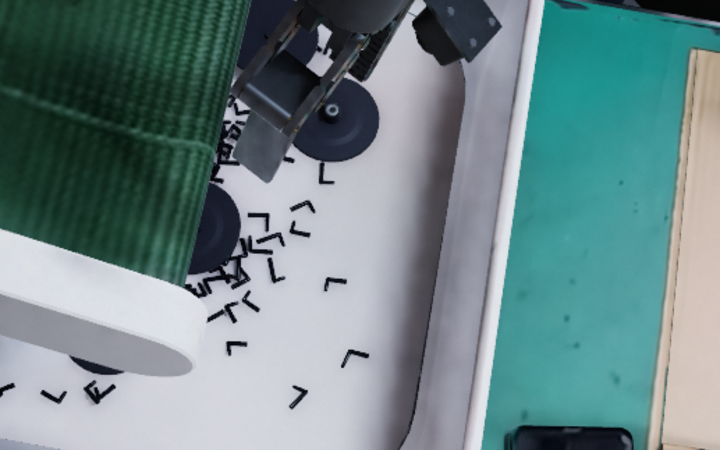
Q: distance from camera to pixel column 27, row 425? Measure in cm.
A: 97.3 cm or so.
Q: Estimate the camera's range to pixel column 304, row 240. Measure in cm.
A: It's roughly 103.1 cm from the lens.
Q: What's the distance from my viewpoint to pixel column 107, row 177? Measure in cm.
A: Estimated at 80.6 cm.
Q: Please report the distance between the lens and pixel column 294, row 368. Measure in cm.
A: Around 99.7 cm.
Q: Estimate how far from the lens pixel column 442, row 151 is. Measure in cm.
A: Its depth is about 106.2 cm.
Q: distance from camera to pixel column 382, row 213? Measure in cm.
A: Pixel column 382, row 213 sits about 104.2 cm away.
Q: Tell me how far into the scene pixel column 408, row 291 sits, measured from the camera. Measure in cm.
A: Maybe 102.1 cm.
